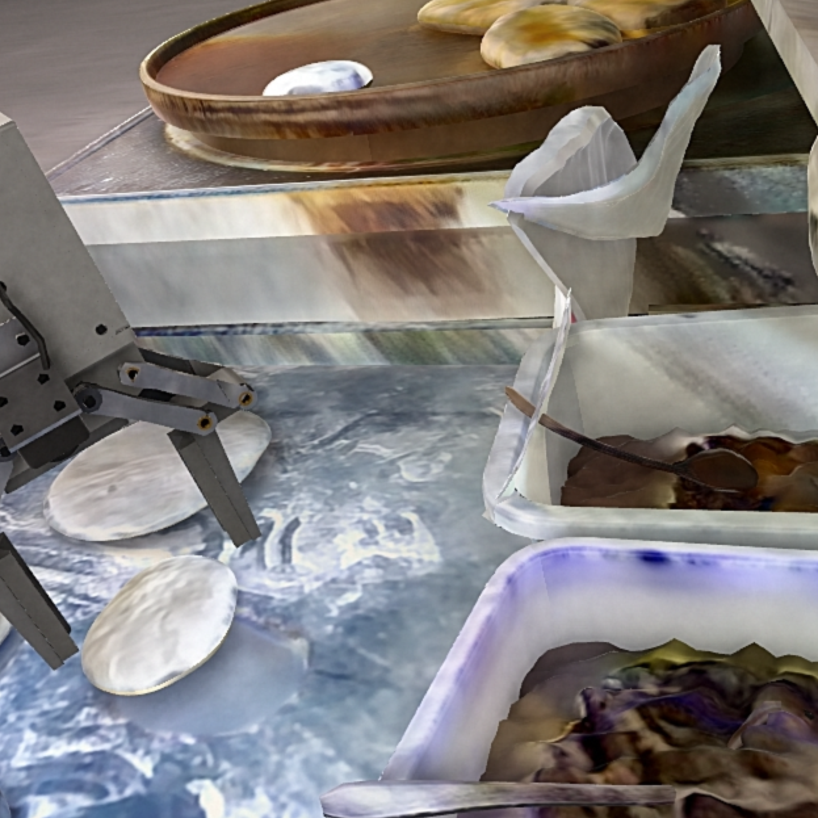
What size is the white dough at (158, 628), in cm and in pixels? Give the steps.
Physical size ≈ 9.3 cm
Endpoints: (99, 688), (224, 564)
Apparent size = √((224 - 99)² + (688 - 564)²) = 176 px
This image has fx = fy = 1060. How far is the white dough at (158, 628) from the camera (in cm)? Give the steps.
Depth = focal length × physical size / apparent size = 1060 × 9.3 / 176 = 56.0 cm
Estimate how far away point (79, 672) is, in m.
0.555
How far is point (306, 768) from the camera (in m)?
0.480
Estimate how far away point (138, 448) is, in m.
0.719
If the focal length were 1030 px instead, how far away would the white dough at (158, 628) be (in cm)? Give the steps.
Depth = focal length × physical size / apparent size = 1030 × 9.3 / 176 = 54.4 cm
